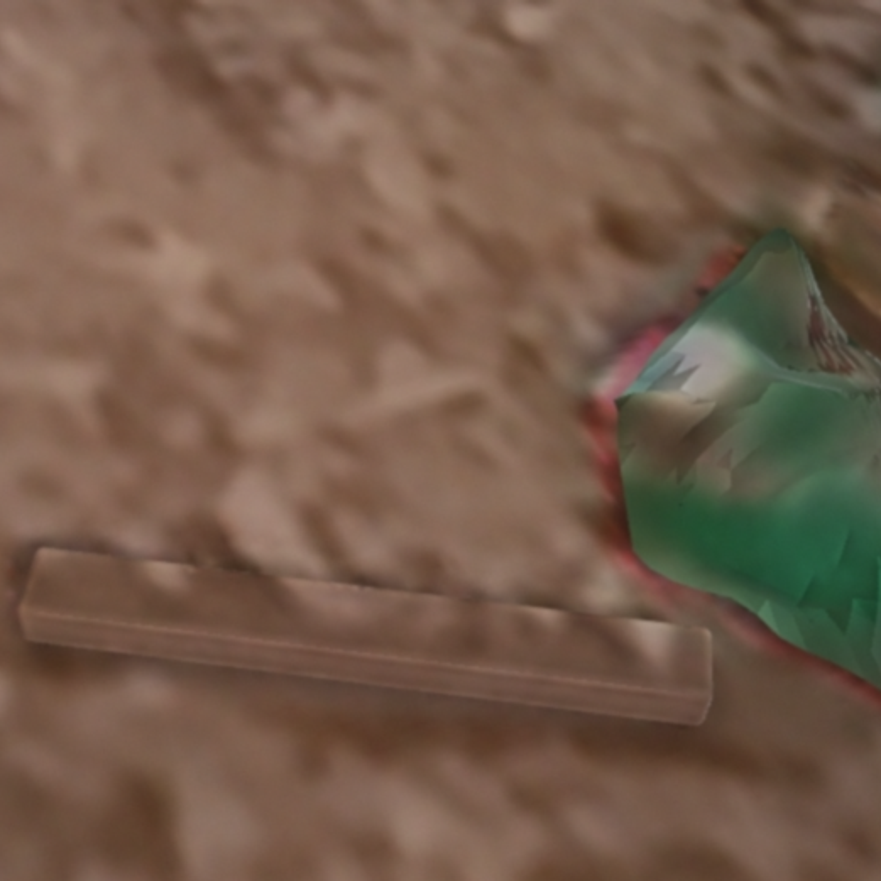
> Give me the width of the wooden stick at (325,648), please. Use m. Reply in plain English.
0.010 meters wide.
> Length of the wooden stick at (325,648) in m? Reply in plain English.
It's 0.070 meters long.
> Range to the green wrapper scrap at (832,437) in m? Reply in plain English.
I'd say 0.175 meters.
